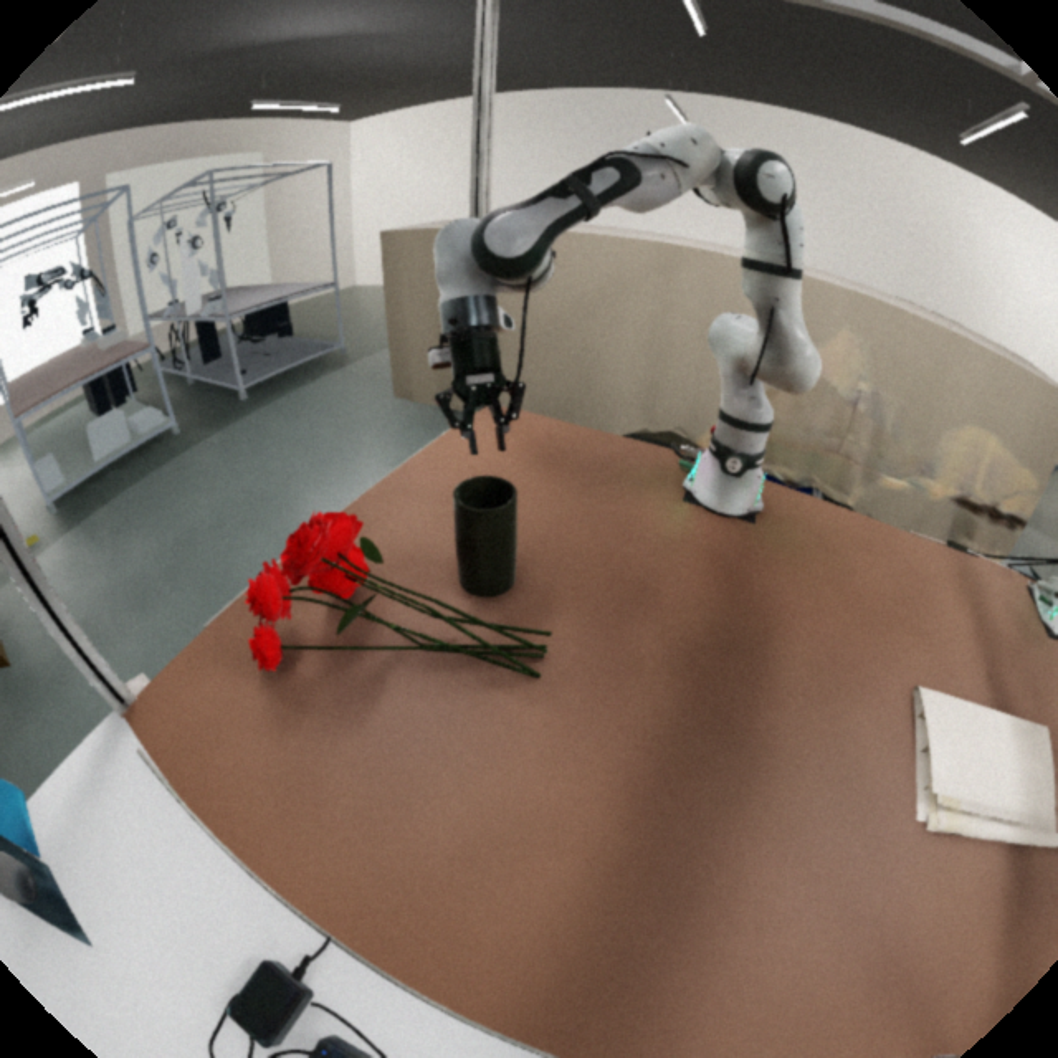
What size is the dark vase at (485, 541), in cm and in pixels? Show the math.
Real size ≈ 18.4 cm
Edges: (485, 476), (485, 596)
Apparent size = 596 − 476 = 120 px
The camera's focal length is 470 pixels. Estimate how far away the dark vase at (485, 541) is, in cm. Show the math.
Distance = focal length × real size ÷ apparent size = 470 × 18.4 ÷ 120 = 72.1 cm
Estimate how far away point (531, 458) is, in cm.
107.4
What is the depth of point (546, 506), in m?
0.927
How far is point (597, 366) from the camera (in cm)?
237.3
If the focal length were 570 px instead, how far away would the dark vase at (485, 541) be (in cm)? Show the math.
Distance = focal length × real size ÷ apparent size = 570 × 18.4 ÷ 120 = 87.4 cm
